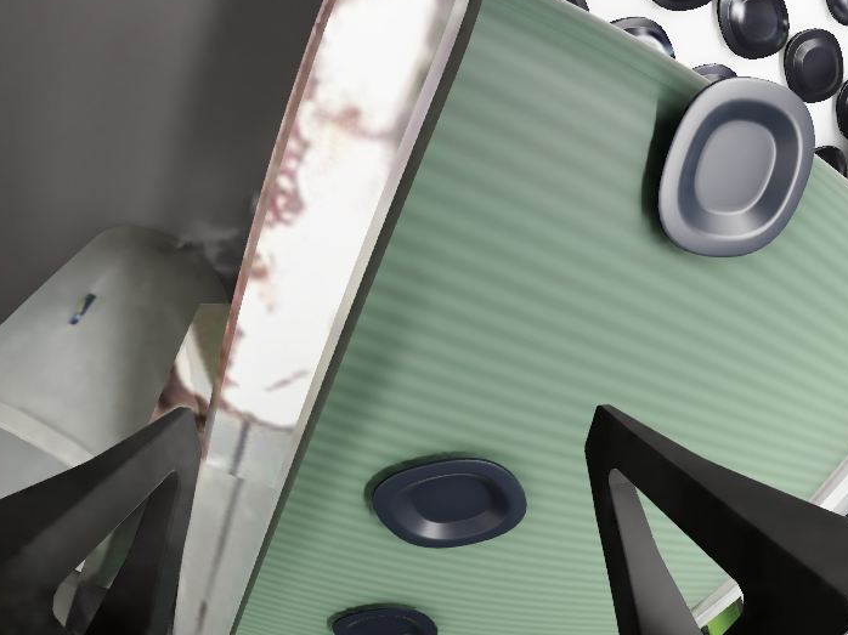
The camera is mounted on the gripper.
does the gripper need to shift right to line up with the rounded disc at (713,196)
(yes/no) Yes
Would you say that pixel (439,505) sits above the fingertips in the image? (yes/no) No.
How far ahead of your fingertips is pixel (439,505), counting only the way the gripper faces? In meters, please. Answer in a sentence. Along the tool axis, pixel (439,505) sits beyond the tool tip by 0.066 m.
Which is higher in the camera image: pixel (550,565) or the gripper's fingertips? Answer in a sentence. In the camera image, the gripper's fingertips appear higher than pixel (550,565).
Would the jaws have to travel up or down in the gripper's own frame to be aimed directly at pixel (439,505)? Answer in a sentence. For pointing at pixel (439,505), the required vertical shift in the gripper frame is down.
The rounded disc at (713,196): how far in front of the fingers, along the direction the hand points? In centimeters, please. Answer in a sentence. Along the gripper's pointing direction, the rounded disc at (713,196) lies ahead of the fingertips by 6.5 cm.
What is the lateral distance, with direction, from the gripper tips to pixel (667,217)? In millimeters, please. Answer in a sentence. To be in line with pixel (667,217), the fingertips should slide 87 mm to the right.
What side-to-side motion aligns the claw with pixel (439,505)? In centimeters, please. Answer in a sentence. The horizontal offset in the image from the tool tip to pixel (439,505) is 2.0 cm to the right.
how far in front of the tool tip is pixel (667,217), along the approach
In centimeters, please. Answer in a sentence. The approach-axis offset between the TCP and pixel (667,217) is 6.0 cm.
